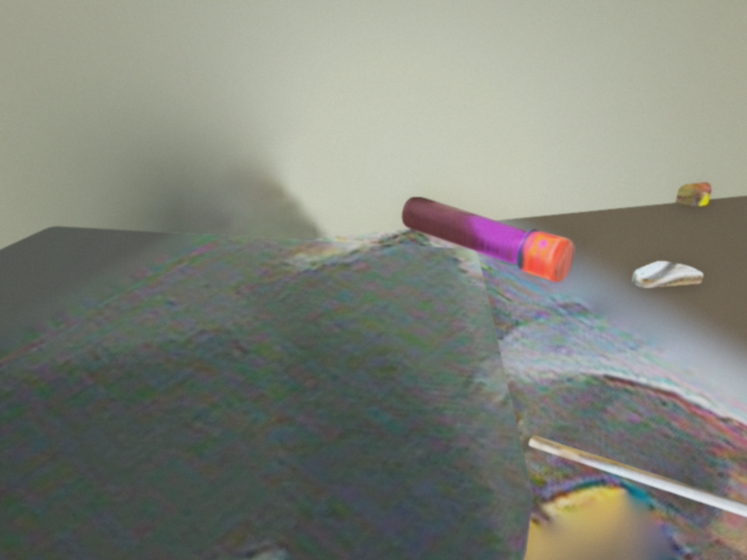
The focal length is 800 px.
[request] how long the marker is? Use cm.
[reply] 8.9 cm
[request] Could you estimate how far the marker is from the camera? Use cm.
[reply] 38.6 cm
[request] How wide does the marker measure? Use cm.
[reply] 1.7 cm
[request] I'd like the distance from the camera to the small whitish wedge. Use cm.
[reply] 37.2 cm
